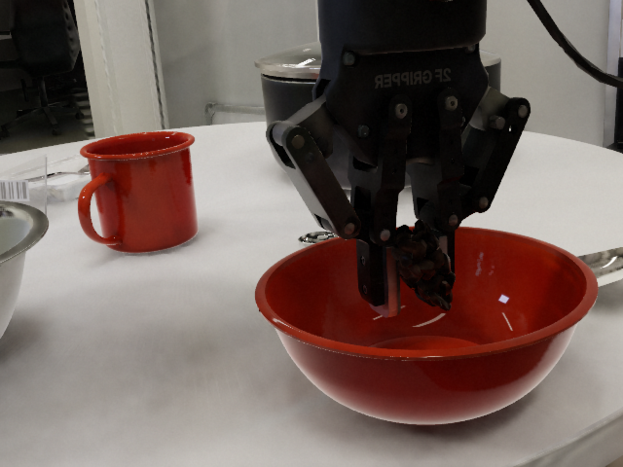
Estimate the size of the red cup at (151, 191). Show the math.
Actual size ≈ 9.4 cm
Edge pixels: (78, 195), (194, 190)
Apparent size = √((194 - 78)² + (195 - 190)²) = 116 px
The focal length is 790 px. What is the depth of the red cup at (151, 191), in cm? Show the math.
Depth = focal length · actual size / apparent size = 790 · 9.4 / 116 = 64.0 cm
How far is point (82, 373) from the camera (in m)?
0.445
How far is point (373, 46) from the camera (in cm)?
32.7
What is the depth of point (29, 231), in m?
0.446
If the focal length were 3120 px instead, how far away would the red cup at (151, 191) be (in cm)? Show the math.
Depth = focal length · actual size / apparent size = 3120 · 9.4 / 116 = 252.8 cm
